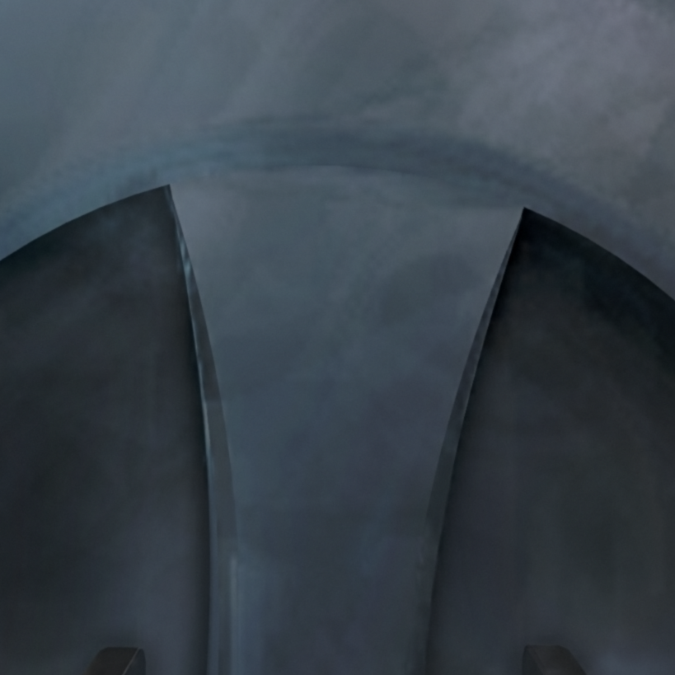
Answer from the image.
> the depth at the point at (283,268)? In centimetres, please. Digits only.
12.7
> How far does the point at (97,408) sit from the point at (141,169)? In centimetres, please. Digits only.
3.9
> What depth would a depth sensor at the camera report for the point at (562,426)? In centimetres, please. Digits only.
14.7
